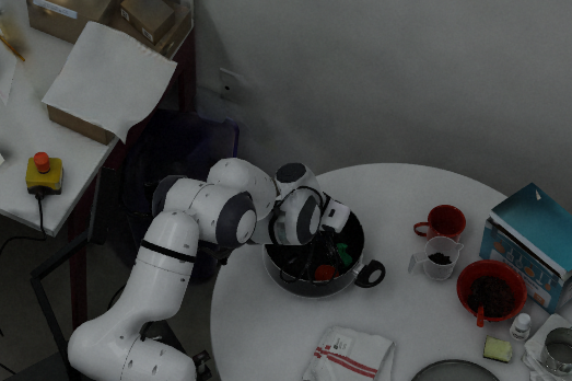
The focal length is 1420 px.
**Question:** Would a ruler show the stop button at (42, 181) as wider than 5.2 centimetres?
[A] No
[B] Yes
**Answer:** B

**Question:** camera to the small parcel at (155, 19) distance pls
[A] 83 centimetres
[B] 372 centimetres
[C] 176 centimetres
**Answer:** B

